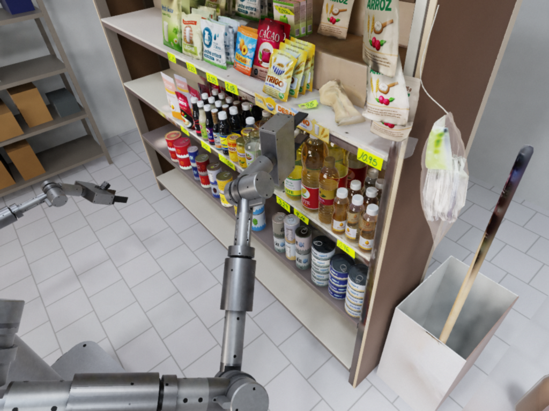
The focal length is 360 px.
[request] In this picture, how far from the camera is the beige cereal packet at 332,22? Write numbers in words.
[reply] one thousand fifteen millimetres
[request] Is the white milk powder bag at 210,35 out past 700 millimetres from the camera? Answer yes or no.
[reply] yes
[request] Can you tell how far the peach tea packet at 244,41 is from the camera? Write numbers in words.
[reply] one thousand one hundred thirty-one millimetres
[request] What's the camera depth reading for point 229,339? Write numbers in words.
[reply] six hundred twenty-six millimetres
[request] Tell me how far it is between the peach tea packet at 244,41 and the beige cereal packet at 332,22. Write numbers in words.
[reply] two hundred eighty-five millimetres
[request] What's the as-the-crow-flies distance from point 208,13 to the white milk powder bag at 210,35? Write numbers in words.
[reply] one hundred twenty-four millimetres
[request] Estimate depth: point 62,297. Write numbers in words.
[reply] one thousand nine hundred forty-five millimetres
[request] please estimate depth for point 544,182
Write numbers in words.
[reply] two thousand one hundred sixty-four millimetres
